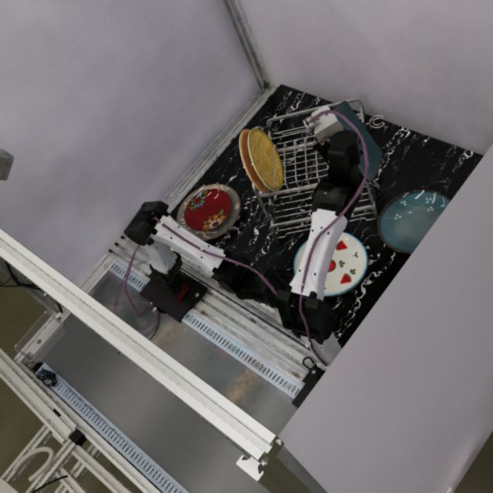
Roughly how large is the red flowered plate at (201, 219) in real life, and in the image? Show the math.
Actual span ~ 16.1 cm
Edge pixels: (184, 221), (230, 198)
Apparent span = sqrt((230 - 184)**2 + (221 - 198)**2) = 51 px
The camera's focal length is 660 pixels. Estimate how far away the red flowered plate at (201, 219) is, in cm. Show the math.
Distance from the camera = focal length * actual span / apparent span = 660 * 16.1 / 51 = 208.4 cm
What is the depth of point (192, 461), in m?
1.69
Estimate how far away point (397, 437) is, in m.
1.01
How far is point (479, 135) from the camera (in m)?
1.85
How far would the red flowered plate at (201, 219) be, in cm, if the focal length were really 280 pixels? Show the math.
Distance from the camera = focal length * actual span / apparent span = 280 * 16.1 / 51 = 88.4 cm
